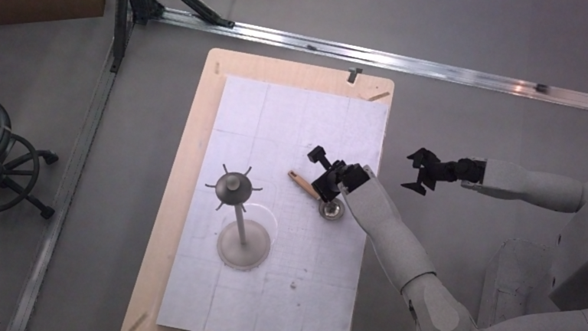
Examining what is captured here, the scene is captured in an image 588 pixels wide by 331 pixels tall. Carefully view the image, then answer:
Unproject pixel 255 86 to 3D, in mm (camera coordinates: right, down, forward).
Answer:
(-118, -243, 2187)

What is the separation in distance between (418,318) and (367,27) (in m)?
1.78

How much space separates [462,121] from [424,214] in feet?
1.46

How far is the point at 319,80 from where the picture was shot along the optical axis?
87.40 inches

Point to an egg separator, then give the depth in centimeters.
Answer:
[328, 208], 200.4 centimeters

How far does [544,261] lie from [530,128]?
70.2 cm

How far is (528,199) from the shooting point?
206.7 centimetres

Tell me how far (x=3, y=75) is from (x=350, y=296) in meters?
1.86

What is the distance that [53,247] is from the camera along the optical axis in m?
2.59

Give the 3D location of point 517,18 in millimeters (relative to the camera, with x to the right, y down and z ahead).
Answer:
(964, -637, 3087)

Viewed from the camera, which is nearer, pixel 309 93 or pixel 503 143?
pixel 309 93

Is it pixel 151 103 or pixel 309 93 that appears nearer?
pixel 309 93

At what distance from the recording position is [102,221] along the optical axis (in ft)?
8.73

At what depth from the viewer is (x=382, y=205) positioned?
1681 mm

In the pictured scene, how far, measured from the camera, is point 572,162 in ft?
9.11

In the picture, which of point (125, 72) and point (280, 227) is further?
point (125, 72)

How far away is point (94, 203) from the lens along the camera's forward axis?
269.3cm

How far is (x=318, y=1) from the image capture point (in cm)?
312.2

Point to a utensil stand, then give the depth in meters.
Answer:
(246, 244), 1.938 meters
